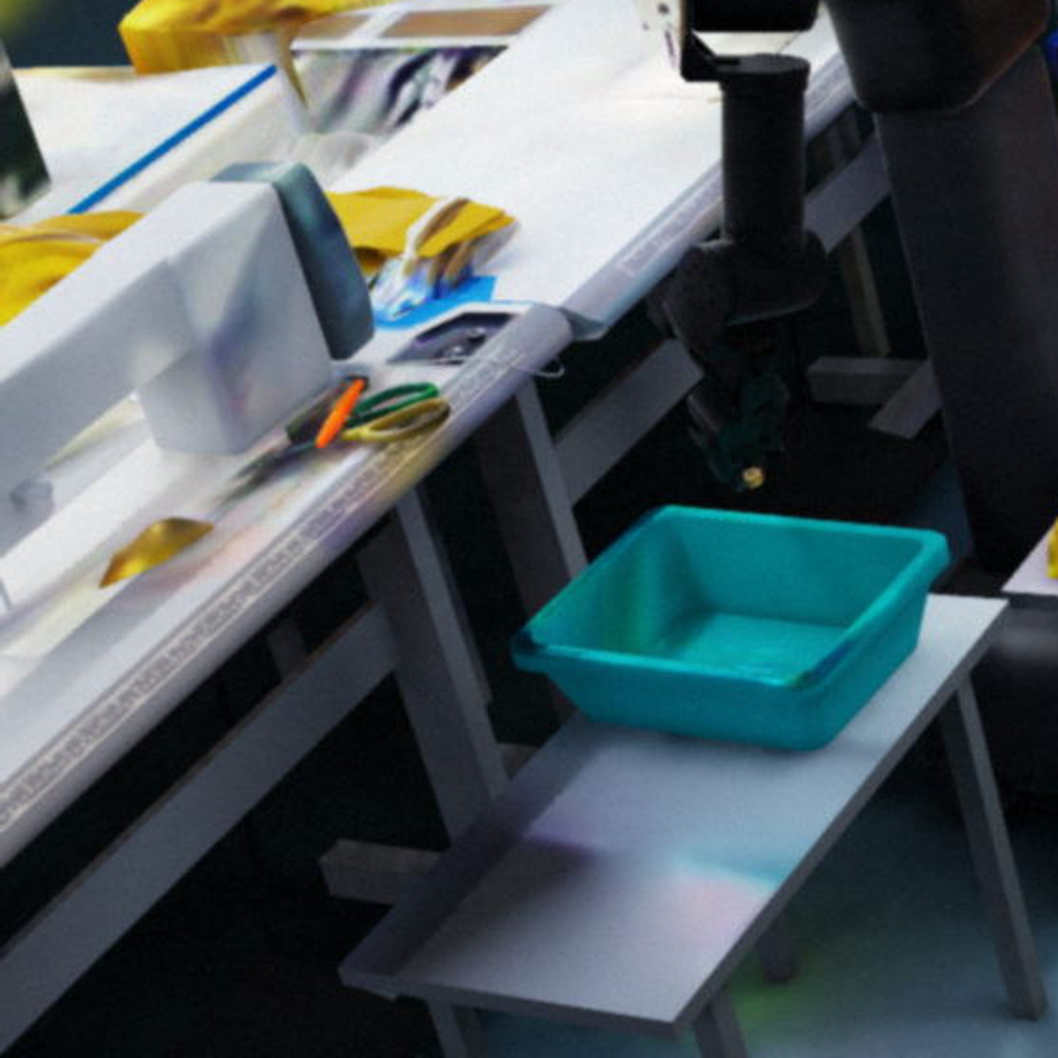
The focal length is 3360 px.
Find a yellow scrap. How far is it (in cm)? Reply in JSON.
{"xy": [138, 549], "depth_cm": 313.0}
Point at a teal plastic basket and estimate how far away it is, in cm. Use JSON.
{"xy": [651, 652], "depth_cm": 337.8}
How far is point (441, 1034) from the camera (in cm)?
312.8
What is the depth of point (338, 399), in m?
3.317
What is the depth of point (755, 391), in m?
3.112
